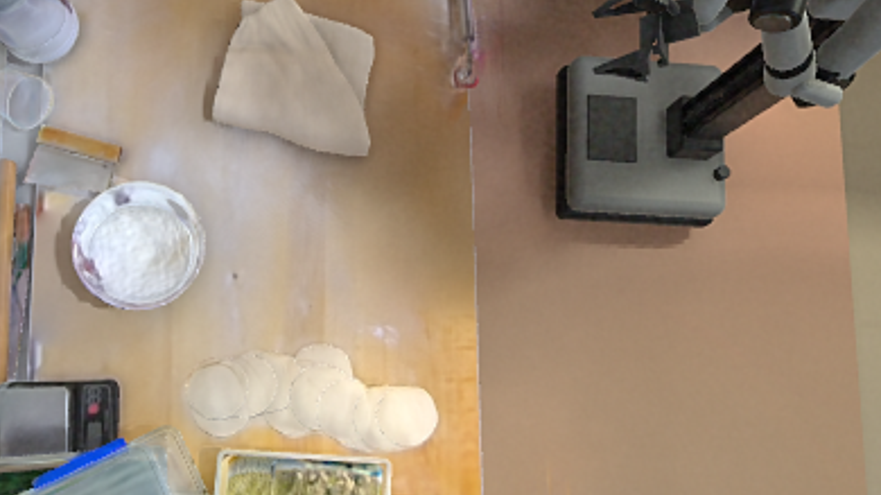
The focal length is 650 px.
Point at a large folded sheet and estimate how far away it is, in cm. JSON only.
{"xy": [263, 64], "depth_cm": 119.6}
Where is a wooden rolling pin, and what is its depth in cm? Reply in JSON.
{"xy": [3, 308], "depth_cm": 116.1}
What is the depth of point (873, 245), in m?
2.14
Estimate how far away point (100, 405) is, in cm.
113.4
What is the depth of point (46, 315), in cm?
116.2
